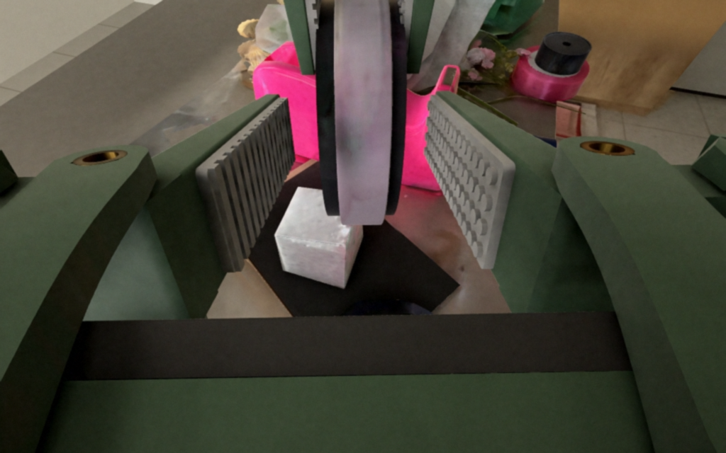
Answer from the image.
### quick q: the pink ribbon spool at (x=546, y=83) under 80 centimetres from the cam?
Yes.

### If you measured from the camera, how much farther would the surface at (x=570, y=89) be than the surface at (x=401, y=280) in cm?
11.9 centimetres.

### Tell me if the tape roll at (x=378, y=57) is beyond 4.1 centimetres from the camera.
Yes.

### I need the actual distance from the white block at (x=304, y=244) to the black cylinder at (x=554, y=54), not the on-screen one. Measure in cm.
34.6 centimetres.

